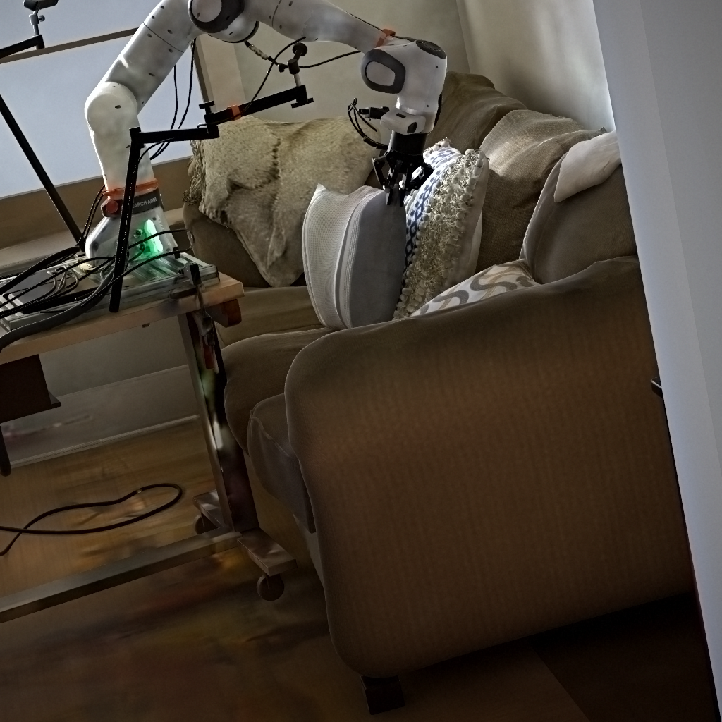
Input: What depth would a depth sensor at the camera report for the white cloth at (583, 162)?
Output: About 4.13 meters
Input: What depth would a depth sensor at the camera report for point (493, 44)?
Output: About 5.63 meters
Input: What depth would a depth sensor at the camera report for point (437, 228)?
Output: About 4.51 meters
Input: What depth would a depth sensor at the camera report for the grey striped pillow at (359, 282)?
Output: About 4.41 meters
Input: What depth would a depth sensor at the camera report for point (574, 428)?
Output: About 3.83 meters
